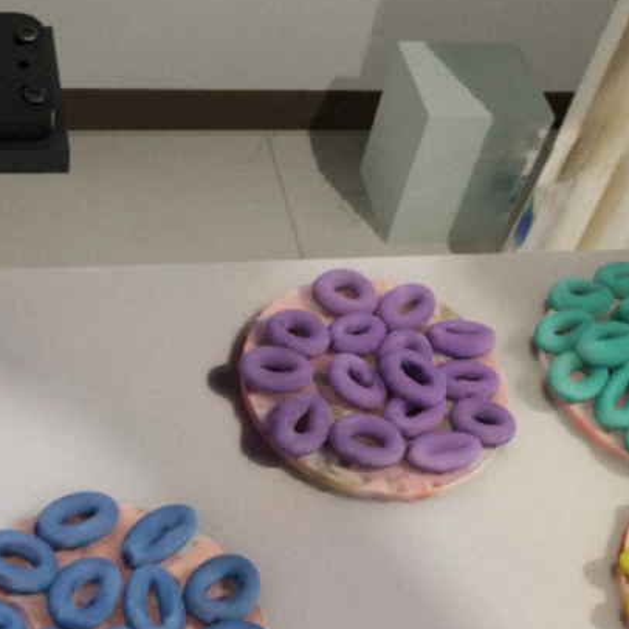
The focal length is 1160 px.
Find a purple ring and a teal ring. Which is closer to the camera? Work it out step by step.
Purple ring: pixel (292, 316), depth ≈ 43.0 cm
Teal ring: pixel (611, 274), depth ≈ 47.4 cm
Comparison: 43.0 < 47.4
Answer: purple ring
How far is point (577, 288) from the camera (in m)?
0.470
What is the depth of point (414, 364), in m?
0.416
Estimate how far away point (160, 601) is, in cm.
35.1
